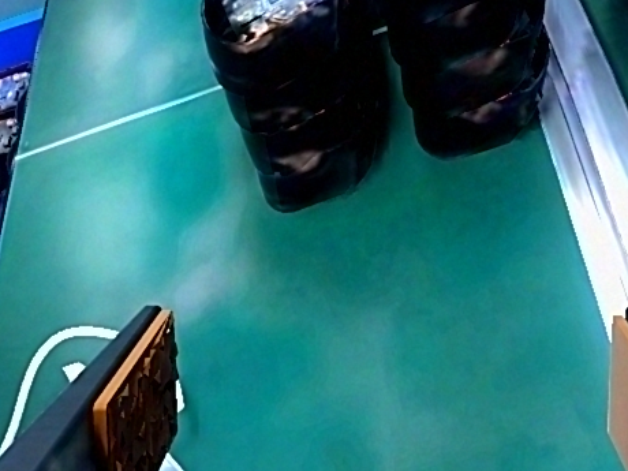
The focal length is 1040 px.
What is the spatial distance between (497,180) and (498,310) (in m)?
0.085

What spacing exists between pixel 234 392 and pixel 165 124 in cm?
23.5

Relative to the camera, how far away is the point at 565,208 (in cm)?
53.1

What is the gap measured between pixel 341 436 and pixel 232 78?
0.185 metres

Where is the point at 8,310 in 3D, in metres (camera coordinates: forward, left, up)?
(0.656, 0.185, -0.045)

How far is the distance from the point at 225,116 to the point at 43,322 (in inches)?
6.84

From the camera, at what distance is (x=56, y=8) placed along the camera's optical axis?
2.857 ft

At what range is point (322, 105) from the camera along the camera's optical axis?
0.550 meters

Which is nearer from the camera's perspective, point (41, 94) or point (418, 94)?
point (418, 94)

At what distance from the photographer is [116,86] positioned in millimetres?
764

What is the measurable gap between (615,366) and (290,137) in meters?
0.381

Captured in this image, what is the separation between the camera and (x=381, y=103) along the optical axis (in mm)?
638

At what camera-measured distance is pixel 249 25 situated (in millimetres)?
519

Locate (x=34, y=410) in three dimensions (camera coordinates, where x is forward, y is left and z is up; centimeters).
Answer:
(59.5, 15.3, -9.6)

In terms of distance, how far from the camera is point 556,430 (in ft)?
1.502

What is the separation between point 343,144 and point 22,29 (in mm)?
624

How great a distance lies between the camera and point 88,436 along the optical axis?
15.9 cm

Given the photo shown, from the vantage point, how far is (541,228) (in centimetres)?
52.9

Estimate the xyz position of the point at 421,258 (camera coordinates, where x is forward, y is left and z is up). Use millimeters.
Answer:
(549, -57, -12)
